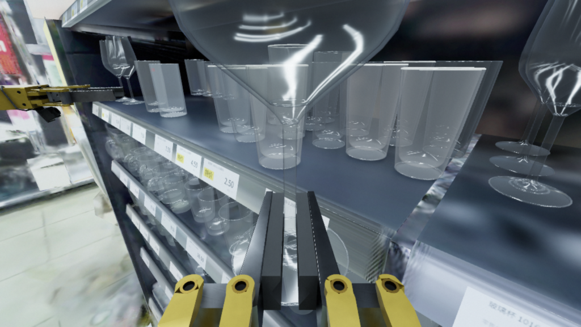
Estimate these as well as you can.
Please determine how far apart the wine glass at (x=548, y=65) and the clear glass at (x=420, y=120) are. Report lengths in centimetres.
10.6 centimetres
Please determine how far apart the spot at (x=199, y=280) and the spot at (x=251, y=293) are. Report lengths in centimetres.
2.1 centimetres
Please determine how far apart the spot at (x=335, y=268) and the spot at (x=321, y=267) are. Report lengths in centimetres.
0.6 centimetres
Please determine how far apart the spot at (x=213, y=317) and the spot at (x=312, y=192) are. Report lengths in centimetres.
9.0 centimetres
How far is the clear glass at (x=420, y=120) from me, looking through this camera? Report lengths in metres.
0.262 metres
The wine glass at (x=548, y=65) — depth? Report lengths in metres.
0.207 metres
